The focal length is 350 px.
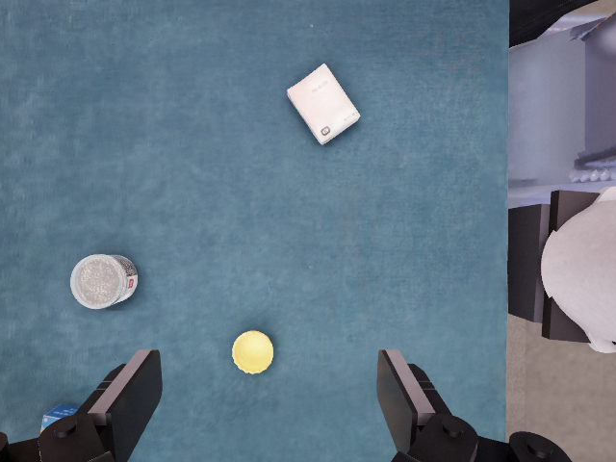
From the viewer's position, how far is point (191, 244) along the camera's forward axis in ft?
1.358

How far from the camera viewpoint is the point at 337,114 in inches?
15.56

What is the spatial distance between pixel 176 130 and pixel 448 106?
1.083ft

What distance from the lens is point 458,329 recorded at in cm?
41.7

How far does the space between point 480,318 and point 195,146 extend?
1.303 ft

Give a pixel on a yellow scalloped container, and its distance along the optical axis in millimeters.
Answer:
(256,356), 408 millimeters

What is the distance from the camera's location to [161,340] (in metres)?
0.410

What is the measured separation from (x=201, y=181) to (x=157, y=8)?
0.738ft

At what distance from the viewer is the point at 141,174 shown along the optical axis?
1.362 ft

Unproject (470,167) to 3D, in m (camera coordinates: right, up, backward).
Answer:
(0.192, 0.075, -0.423)

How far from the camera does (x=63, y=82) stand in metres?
0.417

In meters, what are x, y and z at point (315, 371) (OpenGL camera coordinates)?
(0.008, -0.167, -0.412)

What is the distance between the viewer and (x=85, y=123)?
416 millimetres

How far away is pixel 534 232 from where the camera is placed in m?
0.433

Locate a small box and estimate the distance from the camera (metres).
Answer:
[337,114], 0.395 metres

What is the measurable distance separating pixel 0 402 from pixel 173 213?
316 millimetres
